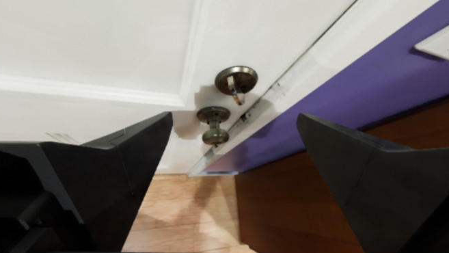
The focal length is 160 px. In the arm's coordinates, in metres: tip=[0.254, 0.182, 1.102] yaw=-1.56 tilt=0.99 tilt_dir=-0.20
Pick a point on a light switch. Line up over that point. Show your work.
Light switch: at (445, 47)
Where the gripper would land: (168, 191)
Error right in the picture ≈ 0.253 m
Error up in the picture ≈ 0.112 m
Picture right, in the arm's axes = (cos(yaw), sin(yaw)) = (cos(-1.56), sin(-1.56)) = (0.011, -1.000)
Picture up, in the arm's axes = (-sin(yaw), cos(yaw)) = (1.000, 0.011)
Move = error right × picture right + error up × picture up = 0.253 × (0.011, -1.000) + 0.112 × (1.000, 0.011) = (0.115, -0.252) m
Goal = tip + move = (0.254, 0.182) + (0.115, -0.252) = (0.369, -0.070) m
Length of the move = √(0.115² + (-0.252)²) = 0.277 m
Lined up already (within 0.02 m)? 0.277 ≥ 0.02, so no
